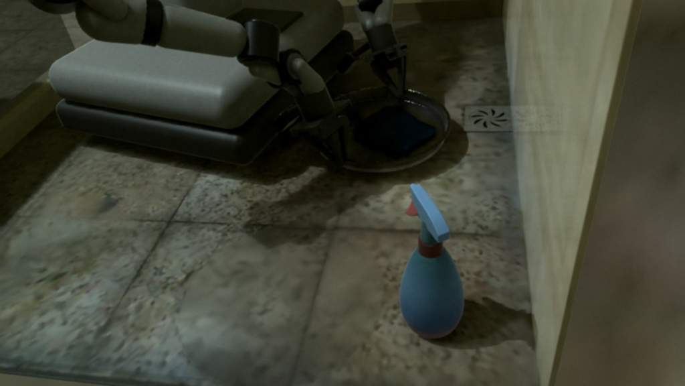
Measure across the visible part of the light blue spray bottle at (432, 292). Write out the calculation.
Actual size ≈ 7.9 cm
Edge pixels: (400, 292), (463, 292)
Size in the image = 463 - 400 = 63 px
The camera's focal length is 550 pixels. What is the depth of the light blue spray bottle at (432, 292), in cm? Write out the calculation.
Depth = focal length × actual size / size in the image = 550 × 7.9 / 63 = 69.0 cm
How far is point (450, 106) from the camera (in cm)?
117.4
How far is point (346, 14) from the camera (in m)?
1.563
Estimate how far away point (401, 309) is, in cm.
71.7
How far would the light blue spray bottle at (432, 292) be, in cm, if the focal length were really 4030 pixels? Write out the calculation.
Depth = focal length × actual size / size in the image = 4030 × 7.9 / 63 = 505.3 cm
